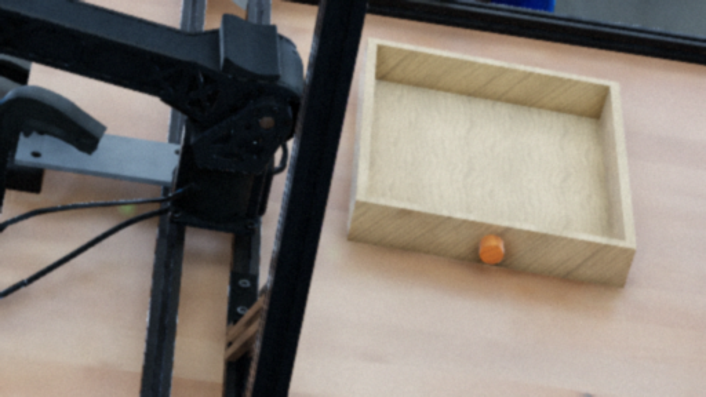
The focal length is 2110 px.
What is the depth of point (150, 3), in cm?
182.8
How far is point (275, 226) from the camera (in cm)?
160.4
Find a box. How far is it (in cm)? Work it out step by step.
Position in the image: (513, 167)
Edge pixels: (354, 138), (630, 186)
Span in pixels = √((630 - 354)² + (186 - 138)²) = 280 px
True span ≈ 22.0 cm
Depth = focal length · true span / span in pixels = 2110 · 22.0 / 280 = 165.8 cm
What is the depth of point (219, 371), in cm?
145.9
